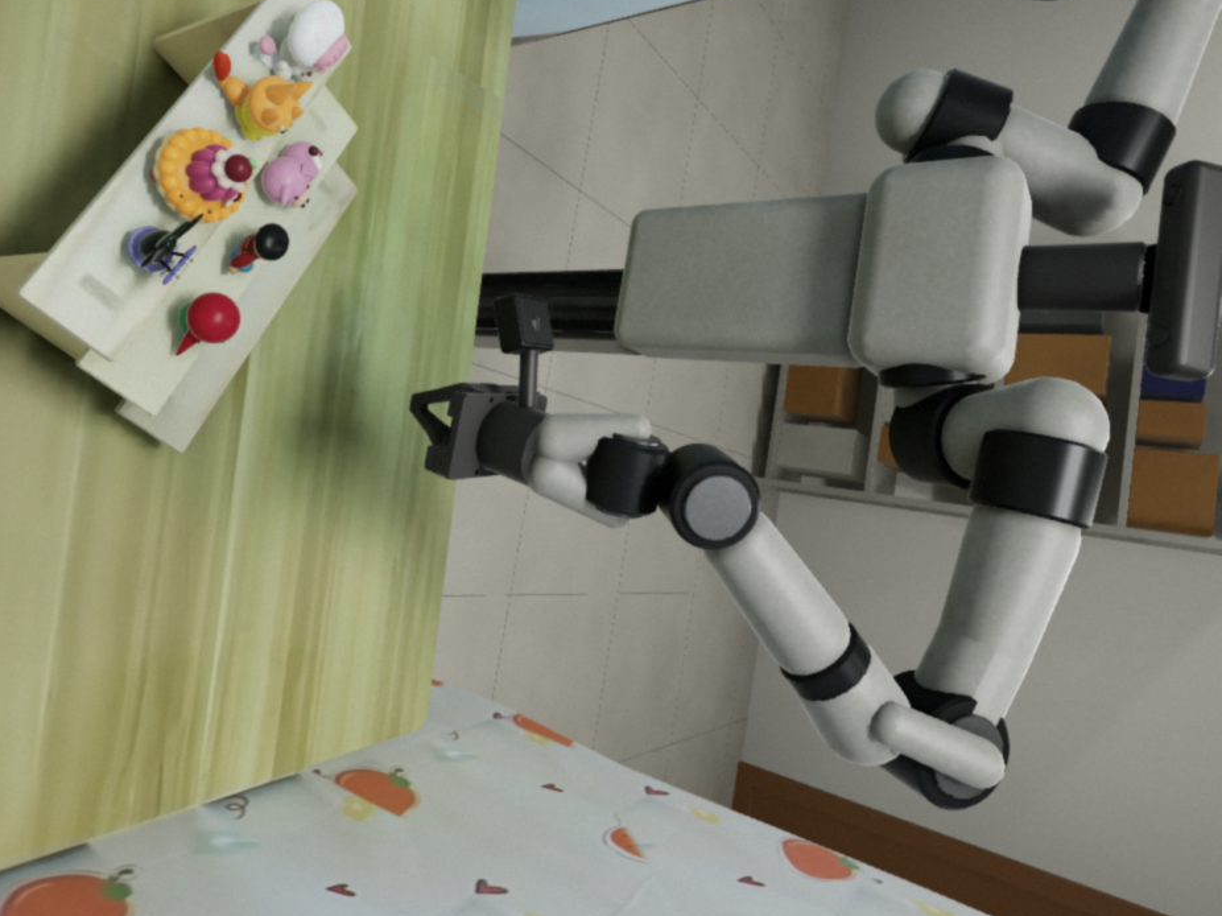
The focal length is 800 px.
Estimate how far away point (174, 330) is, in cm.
57.0
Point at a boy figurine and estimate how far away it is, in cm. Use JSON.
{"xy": [242, 259], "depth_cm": 57.7}
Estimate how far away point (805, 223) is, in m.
0.827
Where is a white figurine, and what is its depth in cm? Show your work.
Location: (320, 27)
Endpoints: (273, 69), (342, 18)
Size in the image = sqrt((342 - 273)^2 + (69 - 18)^2) = 86 px
Physical size: about 5.8 cm
Depth = focal length * physical size / size in the image = 800 * 5.8 / 86 = 54.0 cm
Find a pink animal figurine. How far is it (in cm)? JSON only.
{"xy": [292, 189], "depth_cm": 60.0}
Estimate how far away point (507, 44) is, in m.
0.985
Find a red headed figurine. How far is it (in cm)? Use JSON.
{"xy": [213, 313], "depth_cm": 54.0}
